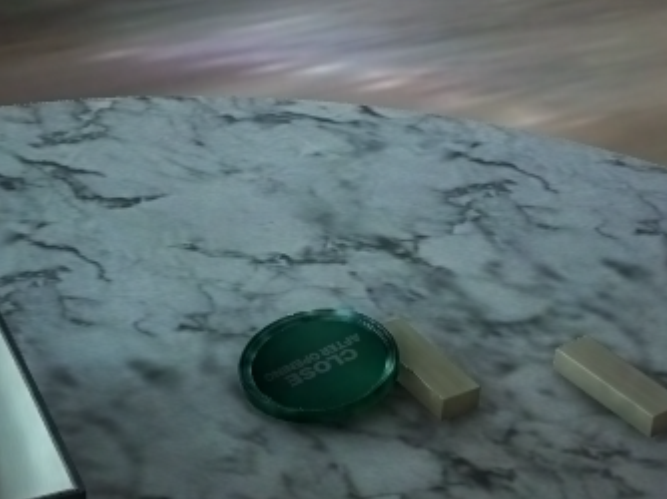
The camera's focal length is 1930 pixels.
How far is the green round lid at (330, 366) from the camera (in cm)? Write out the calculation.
Physical size ≈ 8.7 cm
Opposite edges: (237, 366), (399, 366)
Apparent size = 399 - 237 = 162 px
Depth = focal length × physical size / apparent size = 1930 × 8.7 / 162 = 103.6 cm
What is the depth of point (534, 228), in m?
1.184
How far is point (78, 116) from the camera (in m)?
1.271
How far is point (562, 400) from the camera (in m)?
1.036
